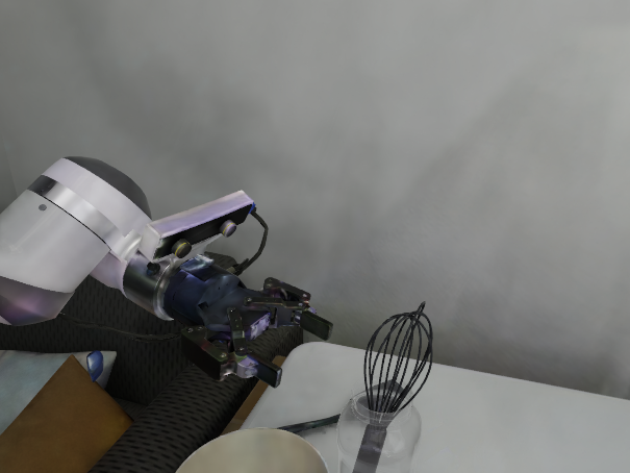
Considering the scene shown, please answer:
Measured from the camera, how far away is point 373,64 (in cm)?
84.0

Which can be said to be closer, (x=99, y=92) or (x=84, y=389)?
(x=84, y=389)

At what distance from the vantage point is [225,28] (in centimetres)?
91.1

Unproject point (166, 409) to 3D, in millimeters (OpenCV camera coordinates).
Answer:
(-219, 260, 758)

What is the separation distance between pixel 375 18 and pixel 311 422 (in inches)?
24.87

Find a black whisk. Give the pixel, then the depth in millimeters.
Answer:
(426,356), 450 millimeters

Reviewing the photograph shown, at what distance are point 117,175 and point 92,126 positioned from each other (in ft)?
2.09

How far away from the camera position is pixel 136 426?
73.2cm

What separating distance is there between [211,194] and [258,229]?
0.395 feet

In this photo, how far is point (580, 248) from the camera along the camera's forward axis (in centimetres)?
82.4

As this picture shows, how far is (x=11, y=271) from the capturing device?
47.1cm

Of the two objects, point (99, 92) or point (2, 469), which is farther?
point (99, 92)

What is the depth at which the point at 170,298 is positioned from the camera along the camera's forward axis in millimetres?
536

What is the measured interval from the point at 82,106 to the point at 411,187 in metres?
0.70

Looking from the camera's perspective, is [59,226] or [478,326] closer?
[59,226]

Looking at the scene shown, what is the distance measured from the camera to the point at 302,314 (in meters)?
0.55

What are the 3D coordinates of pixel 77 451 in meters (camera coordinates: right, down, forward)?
(-0.356, 0.328, 0.783)

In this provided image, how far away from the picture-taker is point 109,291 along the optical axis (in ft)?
3.17
